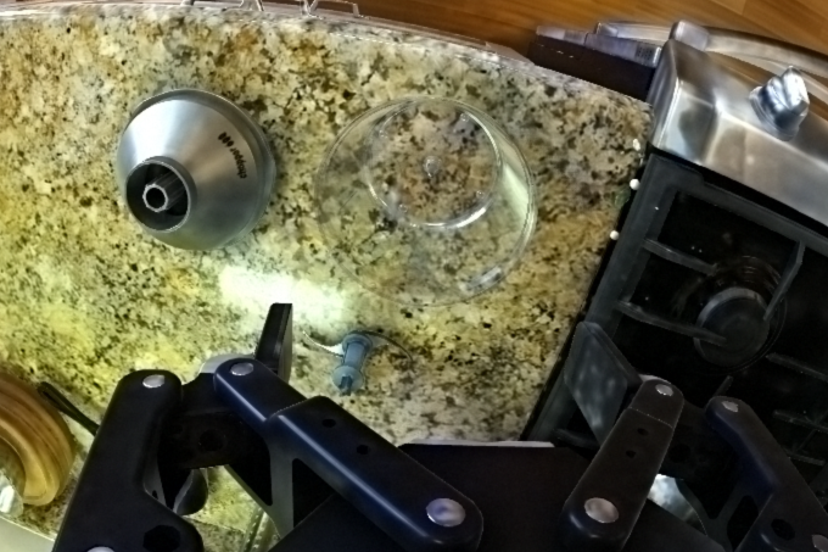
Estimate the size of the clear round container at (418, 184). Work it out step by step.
True size ≈ 13.6 cm
Edges: (348, 123), (503, 279)
Size in pixels = √((503 - 348)² + (279 - 123)²) = 220 px
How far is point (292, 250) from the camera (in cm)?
46.3
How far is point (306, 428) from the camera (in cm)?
9.2
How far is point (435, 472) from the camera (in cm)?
9.4
